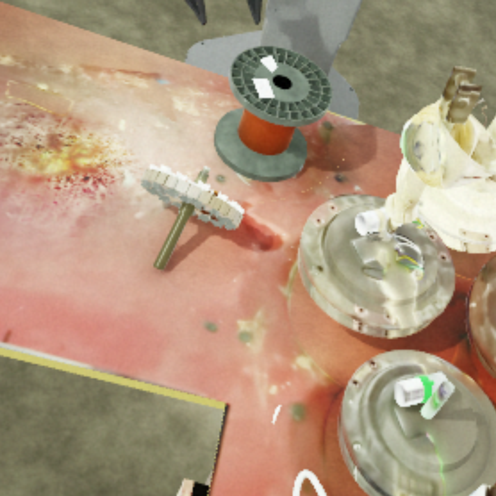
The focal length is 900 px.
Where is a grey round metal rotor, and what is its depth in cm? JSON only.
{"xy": [193, 191], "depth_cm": 111.6}
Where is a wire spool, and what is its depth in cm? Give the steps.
Location: (273, 107)
Opposite edges: (257, 180), (289, 50)
Size in pixels = √((289 - 257)² + (180 - 50)²) = 134 px
Actual size ≈ 19.7 cm
Distance from the camera = focal length × actual size / size in pixels = 900 × 19.7 / 134 = 132.3 cm
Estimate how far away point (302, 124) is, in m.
1.244
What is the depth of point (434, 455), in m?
1.059
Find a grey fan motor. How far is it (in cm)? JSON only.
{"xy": [352, 245], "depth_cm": 118.8}
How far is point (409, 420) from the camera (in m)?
1.076
